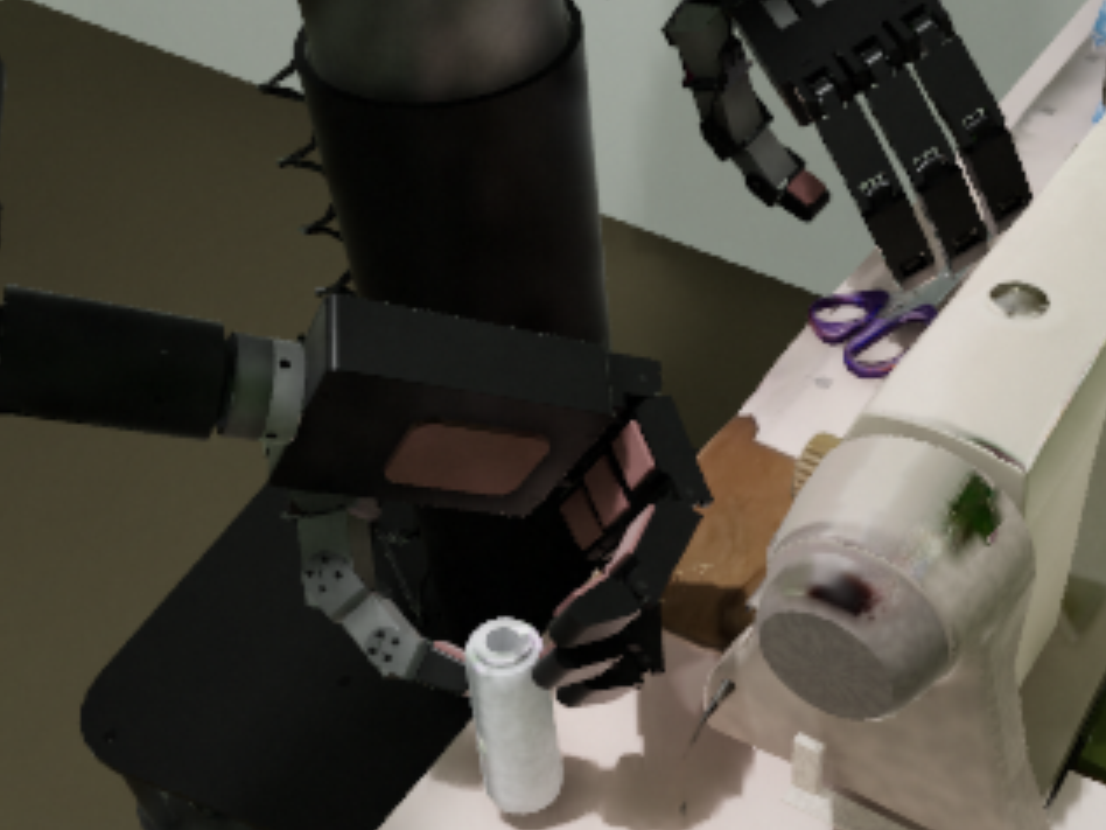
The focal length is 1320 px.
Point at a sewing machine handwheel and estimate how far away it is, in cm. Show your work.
Location: (845, 632)
Endpoints: (774, 560), (913, 700)
Apparent size = √((913 - 774)² + (700 - 560)²) = 197 px
True size ≈ 8.0 cm
Depth = focal length × true size / apparent size = 1320 × 8.0 / 197 = 53.6 cm
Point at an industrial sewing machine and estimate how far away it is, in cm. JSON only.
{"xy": [1048, 429], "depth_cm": 56.3}
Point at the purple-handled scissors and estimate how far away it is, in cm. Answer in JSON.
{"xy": [925, 309], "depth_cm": 93.6}
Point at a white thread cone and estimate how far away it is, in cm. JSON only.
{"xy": [512, 758], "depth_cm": 63.4}
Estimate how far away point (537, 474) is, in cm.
63.8
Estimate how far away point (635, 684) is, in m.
0.629
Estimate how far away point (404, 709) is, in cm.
114.2
